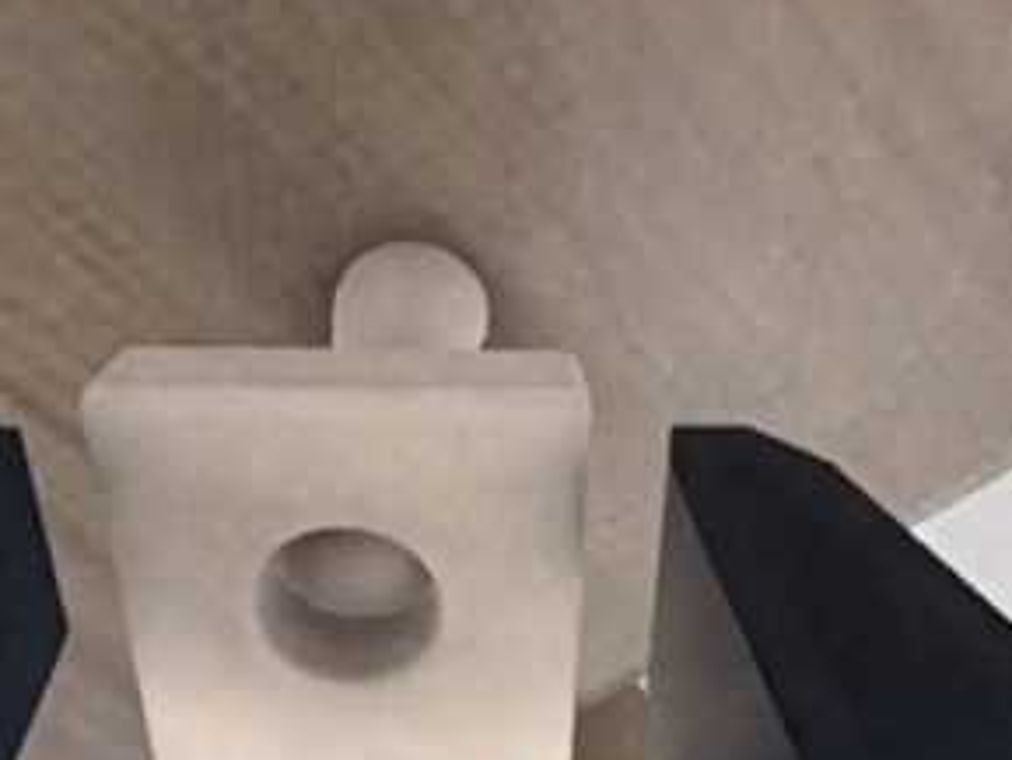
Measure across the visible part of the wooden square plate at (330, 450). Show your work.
Physical size: about 4.2 cm
Opposite edges: (112, 562), (580, 567)
Size in the image = sqrt((580 - 112)^2 + (567 - 562)^2) = 468 px
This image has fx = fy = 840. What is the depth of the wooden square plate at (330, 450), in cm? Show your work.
Depth = focal length * physical size / size in the image = 840 * 4.2 / 468 = 7.5 cm
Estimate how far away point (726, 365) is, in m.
0.140
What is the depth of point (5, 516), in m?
0.064
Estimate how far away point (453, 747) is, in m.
0.085
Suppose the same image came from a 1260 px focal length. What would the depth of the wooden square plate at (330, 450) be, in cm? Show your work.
Depth = focal length * physical size / size in the image = 1260 * 4.2 / 468 = 11.3 cm
